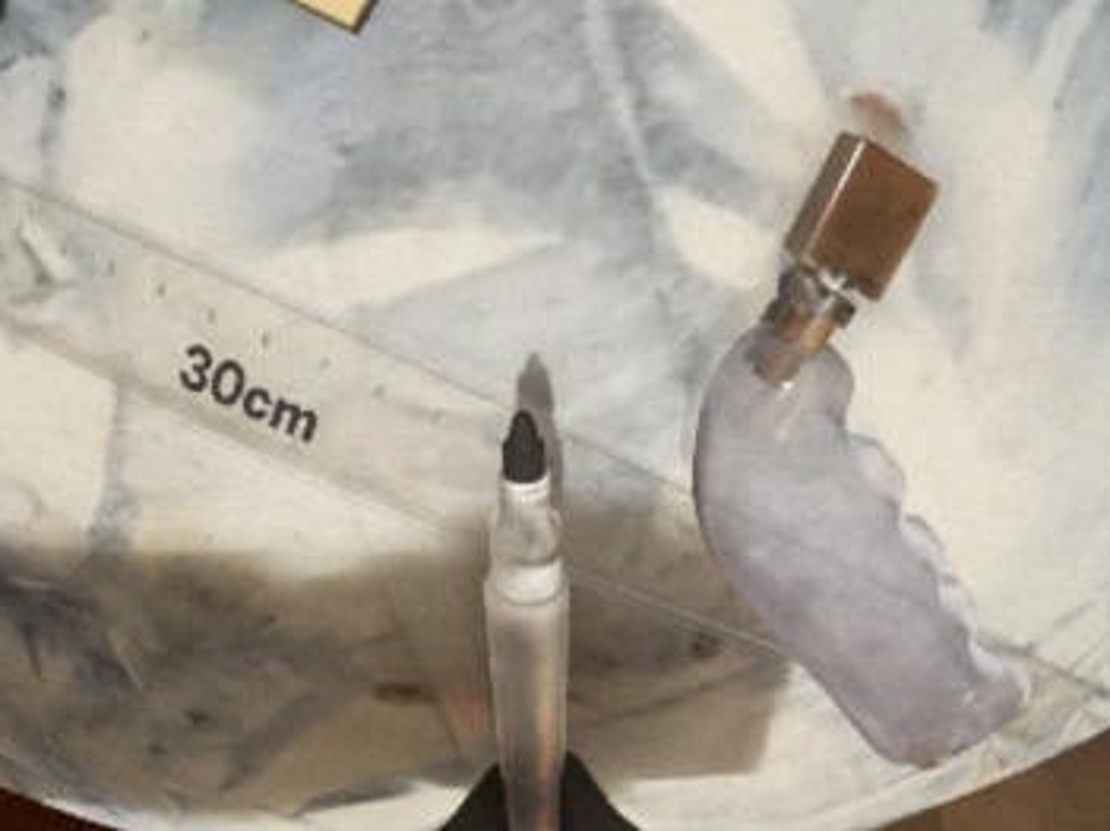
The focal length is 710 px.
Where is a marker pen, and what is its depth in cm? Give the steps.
Pixel: (526, 709)
Edges: (490, 660), (565, 660)
Size in pixels = 565 − 490 = 75 px
Physical size ≈ 1.1 cm
Depth = focal length × physical size / size in pixels = 710 × 1.1 / 75 = 10.4 cm
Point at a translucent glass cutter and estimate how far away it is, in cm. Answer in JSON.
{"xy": [830, 589], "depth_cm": 11.4}
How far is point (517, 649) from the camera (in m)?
0.10
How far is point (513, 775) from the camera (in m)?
0.12
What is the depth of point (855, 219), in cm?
9.0
